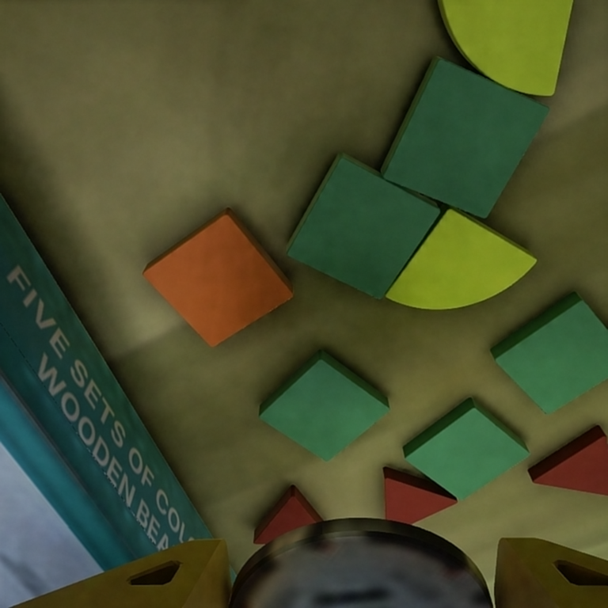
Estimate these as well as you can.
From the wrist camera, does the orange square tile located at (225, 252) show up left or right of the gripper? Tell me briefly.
Left, judging by the image.

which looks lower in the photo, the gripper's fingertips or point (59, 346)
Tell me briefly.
The gripper's fingertips are lower in the photo.

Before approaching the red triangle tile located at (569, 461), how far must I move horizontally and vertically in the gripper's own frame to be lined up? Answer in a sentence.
It's 0.065m to the right and 0.036m down in the gripper's frame.

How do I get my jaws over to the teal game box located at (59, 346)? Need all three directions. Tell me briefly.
The move is 0.065m to the left, 0.010m up and 0.050m forward.

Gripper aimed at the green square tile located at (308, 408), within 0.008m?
no

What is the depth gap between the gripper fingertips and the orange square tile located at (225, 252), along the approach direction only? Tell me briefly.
About 0.060m, forward only.

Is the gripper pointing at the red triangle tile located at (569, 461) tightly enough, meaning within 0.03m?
no

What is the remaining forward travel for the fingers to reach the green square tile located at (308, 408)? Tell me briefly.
Around 0.066m forward.

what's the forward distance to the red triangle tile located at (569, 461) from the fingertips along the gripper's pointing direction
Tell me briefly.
It's 0.072m.

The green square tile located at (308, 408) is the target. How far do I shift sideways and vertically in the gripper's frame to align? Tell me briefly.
Shift 0.009m to the left and 0.016m down.

